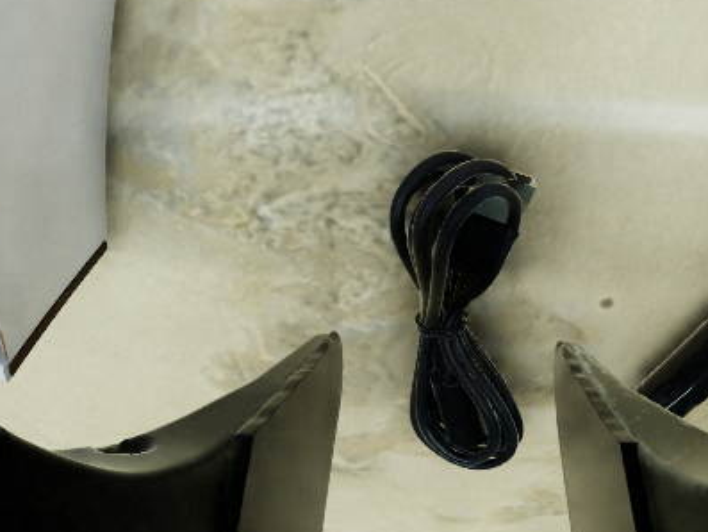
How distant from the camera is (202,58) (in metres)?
0.15

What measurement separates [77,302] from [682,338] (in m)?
0.20

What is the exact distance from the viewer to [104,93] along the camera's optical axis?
15.3cm

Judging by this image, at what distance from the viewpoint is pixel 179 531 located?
70 millimetres

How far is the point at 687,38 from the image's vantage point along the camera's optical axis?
0.405 feet

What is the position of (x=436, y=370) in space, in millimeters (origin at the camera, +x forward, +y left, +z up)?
(174, -23, -30)

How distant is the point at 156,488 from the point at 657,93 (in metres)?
0.14

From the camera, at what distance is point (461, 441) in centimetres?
18.3

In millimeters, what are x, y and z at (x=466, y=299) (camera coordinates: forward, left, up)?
(158, -29, -9)

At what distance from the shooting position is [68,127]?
14.0 cm

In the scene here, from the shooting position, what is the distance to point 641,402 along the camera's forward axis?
95 mm

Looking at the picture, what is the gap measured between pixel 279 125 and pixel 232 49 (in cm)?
2.3

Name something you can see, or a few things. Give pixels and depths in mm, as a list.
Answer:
- white box (52, 218): 145 mm
- black coiled charging cable (478, 222): 142 mm

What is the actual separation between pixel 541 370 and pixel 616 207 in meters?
0.06

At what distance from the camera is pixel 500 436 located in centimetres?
17.6
